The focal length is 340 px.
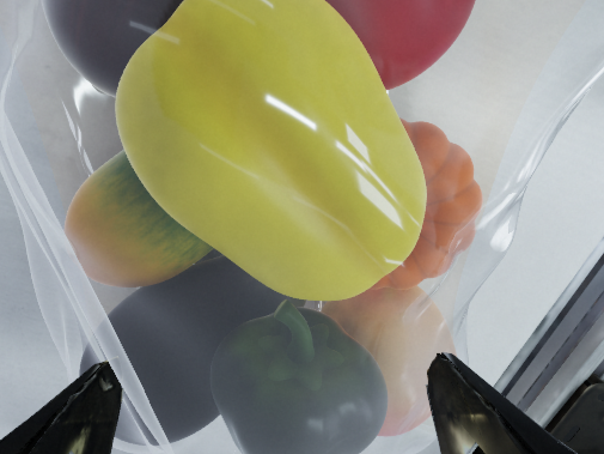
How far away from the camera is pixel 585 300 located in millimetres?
259

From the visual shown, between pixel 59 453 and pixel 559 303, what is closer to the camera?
pixel 59 453

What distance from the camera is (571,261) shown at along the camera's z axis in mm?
234

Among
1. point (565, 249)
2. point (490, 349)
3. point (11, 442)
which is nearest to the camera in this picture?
point (11, 442)

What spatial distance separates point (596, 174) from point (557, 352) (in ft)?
0.439

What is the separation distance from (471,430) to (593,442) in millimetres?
276

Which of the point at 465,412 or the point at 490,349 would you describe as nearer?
the point at 465,412

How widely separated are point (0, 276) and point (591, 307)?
0.390m

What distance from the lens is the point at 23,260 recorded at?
0.195m

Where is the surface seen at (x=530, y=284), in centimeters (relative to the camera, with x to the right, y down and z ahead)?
(14.8, 3.8, 23.7)

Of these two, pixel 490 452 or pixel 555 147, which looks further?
pixel 555 147

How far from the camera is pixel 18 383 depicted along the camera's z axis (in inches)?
8.82

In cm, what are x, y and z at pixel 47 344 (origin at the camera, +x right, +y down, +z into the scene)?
(-17.1, 7.8, 21.6)

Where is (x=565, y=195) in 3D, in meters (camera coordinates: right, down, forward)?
(0.155, -0.018, 0.218)

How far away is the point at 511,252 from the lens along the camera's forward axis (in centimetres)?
22.7

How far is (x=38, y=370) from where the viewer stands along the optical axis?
22.2cm

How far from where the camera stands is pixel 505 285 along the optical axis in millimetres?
236

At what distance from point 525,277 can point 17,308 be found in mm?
328

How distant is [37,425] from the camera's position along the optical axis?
0.218 feet

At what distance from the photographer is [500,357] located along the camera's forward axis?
0.841 ft

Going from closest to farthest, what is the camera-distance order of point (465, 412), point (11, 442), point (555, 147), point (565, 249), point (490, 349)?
point (11, 442) < point (465, 412) < point (555, 147) < point (565, 249) < point (490, 349)

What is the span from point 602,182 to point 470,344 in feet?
0.418

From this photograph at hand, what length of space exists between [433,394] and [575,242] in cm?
19.1
